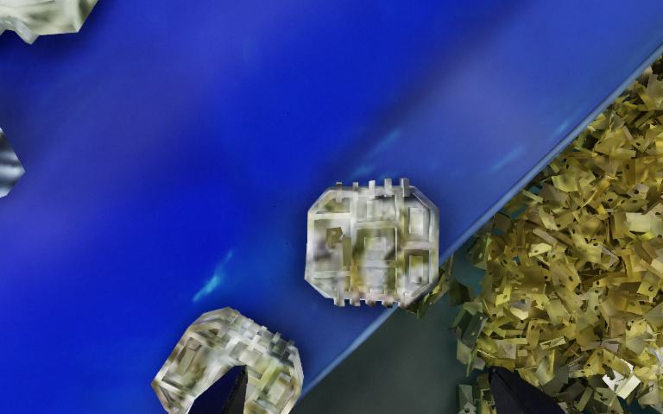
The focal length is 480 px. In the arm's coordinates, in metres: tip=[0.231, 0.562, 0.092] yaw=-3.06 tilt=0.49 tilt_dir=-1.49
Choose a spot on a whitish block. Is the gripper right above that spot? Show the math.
Whitish block: pixel (376, 232)
Where the gripper would land: (358, 327)
Offset right in the image ≈ 0.006 m
Offset up in the image ≈ 0.037 m
Image right, in the arm's axes = (cos(yaw), sin(yaw)) = (cos(-3.06), sin(-3.06)) = (-0.997, -0.082)
Image up, in the arm's axes = (-sin(yaw), cos(yaw)) = (0.082, -0.997)
Move = offset right × image right + offset up × image up = 0.006 × (-0.997, -0.082) + 0.037 × (0.082, -0.997) = (-0.003, -0.037) m
Target = tip + move = (0.231, 0.562) + (-0.003, -0.037) = (0.228, 0.525) m
Length of the move = √((-0.003)² + (-0.037)²) = 0.037 m
Lined up (within 0.02 m)? 0.037 ≥ 0.02, so no
